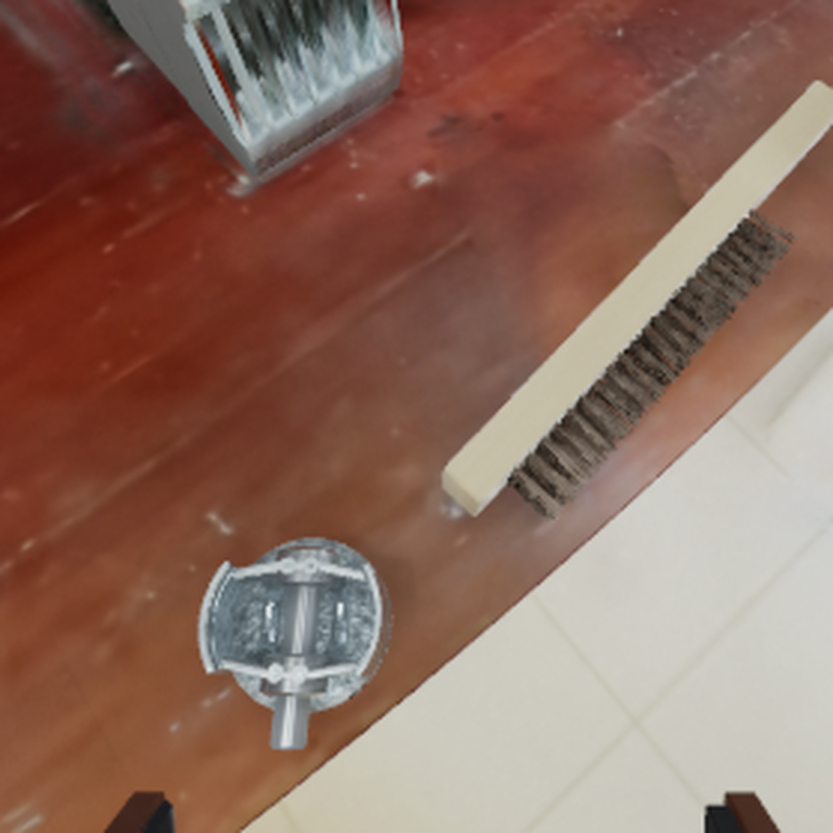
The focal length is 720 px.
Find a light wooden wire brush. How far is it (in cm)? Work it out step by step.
Location: (574, 362)
Opposite edges: (627, 277), (703, 348)
Span in pixels = √((703 − 627)² + (348 − 277)²) = 104 px
Actual span ≈ 3.7 cm
Depth = focal length × actual span / span in pixels = 720 × 3.7 / 104 = 25.6 cm
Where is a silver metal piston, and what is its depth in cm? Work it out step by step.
Location: (294, 664)
Opposite edges: (246, 567), (355, 695)
Span in pixels = √((355 − 246)² + (695 − 567)²) = 168 px
Actual span ≈ 4.9 cm
Depth = focal length × actual span / span in pixels = 720 × 4.9 / 168 = 21.0 cm
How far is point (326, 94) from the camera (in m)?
0.282
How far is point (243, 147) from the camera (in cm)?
27.4
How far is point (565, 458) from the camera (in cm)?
22.9
